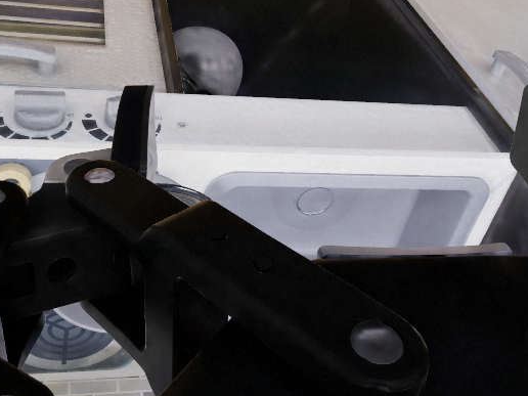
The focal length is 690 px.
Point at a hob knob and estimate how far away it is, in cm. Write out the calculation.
Location: (28, 107)
Opposite edges: (13, 110), (65, 110)
Size in pixels = 65 − 13 = 52 px
Physical size ≈ 3.9 cm
Depth = focal length × physical size ÷ size in pixels = 690 × 3.9 ÷ 52 = 51.8 cm
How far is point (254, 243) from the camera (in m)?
0.094
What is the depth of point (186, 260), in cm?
9.2
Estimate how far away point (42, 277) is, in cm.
11.3
